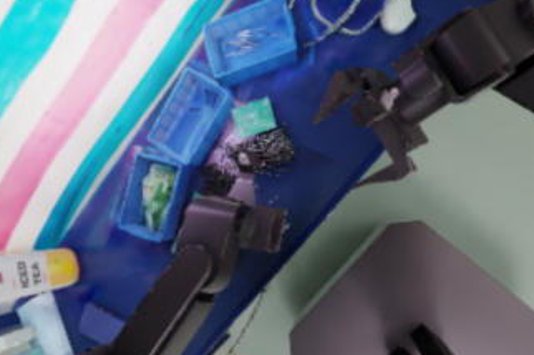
(1) I need the length of the blue bin at column 276, row 58.
Solution: 148 millimeters.
(2) What is the distance between the camera and the blue bin at column 276, row 58?
Solution: 534 millimeters.
